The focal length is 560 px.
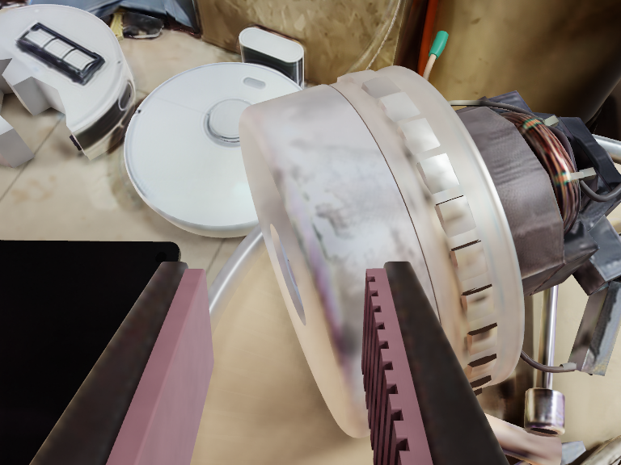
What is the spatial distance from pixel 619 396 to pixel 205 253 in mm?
751

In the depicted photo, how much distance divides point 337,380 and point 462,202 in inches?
2.87

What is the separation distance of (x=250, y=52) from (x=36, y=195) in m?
0.47

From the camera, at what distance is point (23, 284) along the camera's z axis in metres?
0.59

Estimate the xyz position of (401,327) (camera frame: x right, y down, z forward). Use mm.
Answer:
(12, 12, 74)

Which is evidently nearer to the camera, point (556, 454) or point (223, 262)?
point (556, 454)

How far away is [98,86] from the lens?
39.46 inches

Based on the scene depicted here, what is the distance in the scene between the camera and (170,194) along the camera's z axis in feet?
3.01

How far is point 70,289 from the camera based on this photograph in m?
0.59

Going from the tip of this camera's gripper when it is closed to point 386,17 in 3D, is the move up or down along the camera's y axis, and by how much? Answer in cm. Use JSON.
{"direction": "up", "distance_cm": 36.2}

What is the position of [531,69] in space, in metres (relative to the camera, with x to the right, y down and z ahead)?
(0.345, -0.254, 0.877)

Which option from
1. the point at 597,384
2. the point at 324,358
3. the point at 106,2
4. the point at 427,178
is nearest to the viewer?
the point at 427,178

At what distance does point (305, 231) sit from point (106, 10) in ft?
3.88

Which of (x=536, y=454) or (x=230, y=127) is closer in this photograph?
(x=536, y=454)

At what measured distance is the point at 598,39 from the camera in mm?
807

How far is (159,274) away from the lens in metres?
0.09

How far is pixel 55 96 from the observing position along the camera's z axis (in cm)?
103.2

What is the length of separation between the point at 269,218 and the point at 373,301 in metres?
0.16

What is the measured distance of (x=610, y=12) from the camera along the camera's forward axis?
0.76 m

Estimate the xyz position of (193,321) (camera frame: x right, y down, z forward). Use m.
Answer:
(-0.017, 0.013, 0.080)

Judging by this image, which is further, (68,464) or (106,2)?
(106,2)

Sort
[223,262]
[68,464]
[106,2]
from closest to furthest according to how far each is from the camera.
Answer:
[68,464], [223,262], [106,2]

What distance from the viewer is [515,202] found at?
211 mm

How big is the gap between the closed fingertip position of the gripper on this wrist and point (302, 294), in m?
0.12

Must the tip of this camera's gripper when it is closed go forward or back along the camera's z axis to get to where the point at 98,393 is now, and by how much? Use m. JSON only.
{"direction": "back", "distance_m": 0.030}

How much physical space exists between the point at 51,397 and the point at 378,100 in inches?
18.94

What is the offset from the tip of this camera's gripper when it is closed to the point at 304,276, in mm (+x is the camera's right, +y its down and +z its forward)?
(2, 0, 97)
